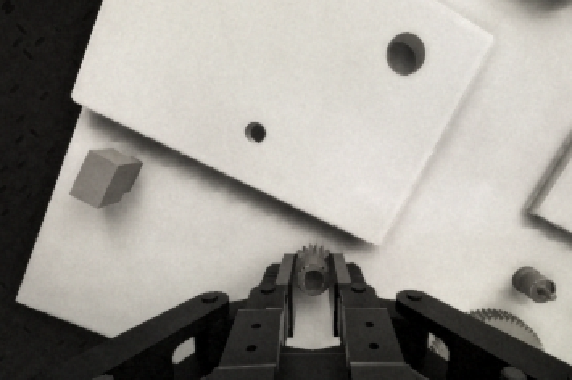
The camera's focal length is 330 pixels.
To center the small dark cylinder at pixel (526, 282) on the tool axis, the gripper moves 109mm right and 8mm down.
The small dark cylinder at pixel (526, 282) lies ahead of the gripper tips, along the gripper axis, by 9mm.
